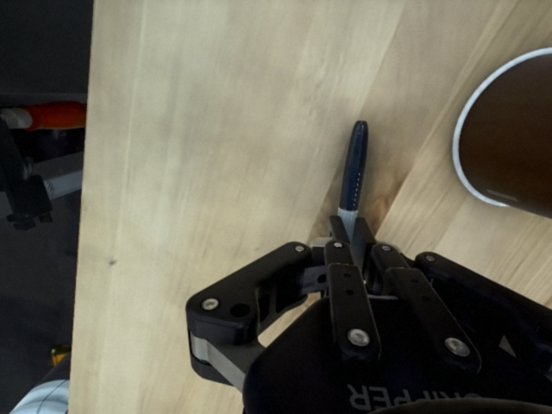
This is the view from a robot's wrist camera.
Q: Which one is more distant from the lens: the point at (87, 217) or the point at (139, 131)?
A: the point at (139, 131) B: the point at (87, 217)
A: B
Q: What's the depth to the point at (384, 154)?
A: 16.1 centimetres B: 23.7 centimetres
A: A
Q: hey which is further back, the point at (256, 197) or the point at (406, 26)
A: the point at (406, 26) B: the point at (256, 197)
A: B
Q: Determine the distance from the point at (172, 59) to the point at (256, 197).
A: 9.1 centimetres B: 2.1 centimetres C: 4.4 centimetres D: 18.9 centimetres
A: A
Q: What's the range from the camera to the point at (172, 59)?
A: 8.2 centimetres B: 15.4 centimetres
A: B
